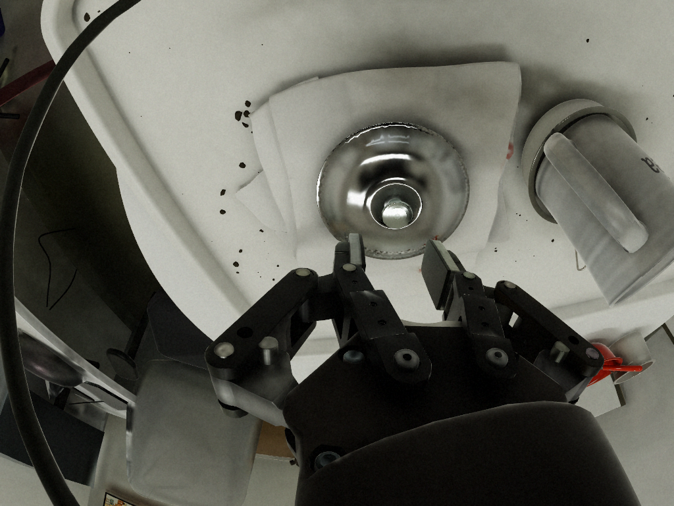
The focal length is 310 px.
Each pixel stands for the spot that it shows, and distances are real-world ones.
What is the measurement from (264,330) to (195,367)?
4.155ft

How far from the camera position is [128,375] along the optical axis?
813mm

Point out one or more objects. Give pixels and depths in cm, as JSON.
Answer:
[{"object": "pot lid", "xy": [366, 195], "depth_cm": 17.8}, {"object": "grey mug", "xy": [601, 168], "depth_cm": 12.4}]

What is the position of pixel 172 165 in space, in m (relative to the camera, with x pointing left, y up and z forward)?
(0.125, 0.066, 0.210)

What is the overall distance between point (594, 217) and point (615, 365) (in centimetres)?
48.6

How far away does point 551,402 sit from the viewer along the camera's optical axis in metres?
0.042

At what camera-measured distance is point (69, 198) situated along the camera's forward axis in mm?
1139

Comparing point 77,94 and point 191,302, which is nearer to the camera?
point 77,94

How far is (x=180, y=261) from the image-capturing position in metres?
0.300

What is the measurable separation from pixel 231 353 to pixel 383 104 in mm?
149

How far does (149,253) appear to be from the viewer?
294 millimetres

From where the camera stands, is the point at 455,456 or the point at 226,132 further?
the point at 226,132

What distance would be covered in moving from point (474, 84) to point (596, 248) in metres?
0.113

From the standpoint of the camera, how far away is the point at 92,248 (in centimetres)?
140.4

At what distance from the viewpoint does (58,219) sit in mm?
1242

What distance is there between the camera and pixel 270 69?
0.525ft

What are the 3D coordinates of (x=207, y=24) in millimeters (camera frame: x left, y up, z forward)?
(75, 132, 137)

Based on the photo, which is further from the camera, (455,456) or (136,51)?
(136,51)
